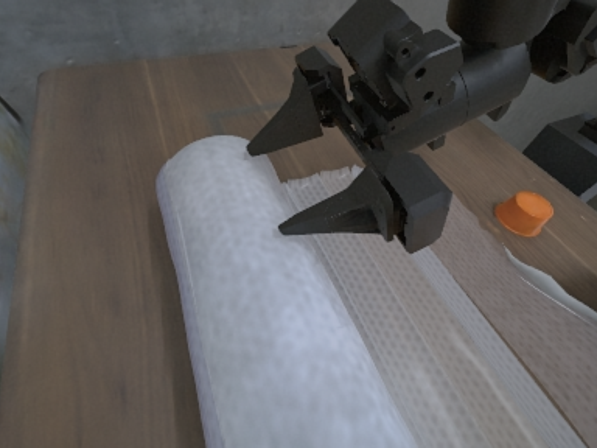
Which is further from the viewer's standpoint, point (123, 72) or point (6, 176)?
point (123, 72)

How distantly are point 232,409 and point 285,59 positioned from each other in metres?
0.661

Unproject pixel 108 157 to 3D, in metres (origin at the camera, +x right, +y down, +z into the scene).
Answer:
(-0.269, -0.093, 0.405)

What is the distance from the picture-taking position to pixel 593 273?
35.2 cm

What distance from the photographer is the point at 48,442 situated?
22.1 cm

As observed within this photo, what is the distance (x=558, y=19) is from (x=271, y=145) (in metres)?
0.210

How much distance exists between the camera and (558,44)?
0.190 meters

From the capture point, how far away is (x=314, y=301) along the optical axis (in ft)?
0.606

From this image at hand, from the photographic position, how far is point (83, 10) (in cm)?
49.0

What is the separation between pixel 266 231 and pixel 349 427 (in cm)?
12.8

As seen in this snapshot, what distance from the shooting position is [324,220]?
190 mm

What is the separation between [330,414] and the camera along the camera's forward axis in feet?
0.471

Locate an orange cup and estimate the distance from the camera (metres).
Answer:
(530, 218), 0.361 metres

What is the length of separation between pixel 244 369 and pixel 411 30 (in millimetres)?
195

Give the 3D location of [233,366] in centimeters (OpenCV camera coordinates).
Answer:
(-3.7, 8.1, 16.1)

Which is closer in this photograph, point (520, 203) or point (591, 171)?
point (520, 203)

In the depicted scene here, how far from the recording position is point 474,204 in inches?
16.05

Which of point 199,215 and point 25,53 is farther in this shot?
point 25,53
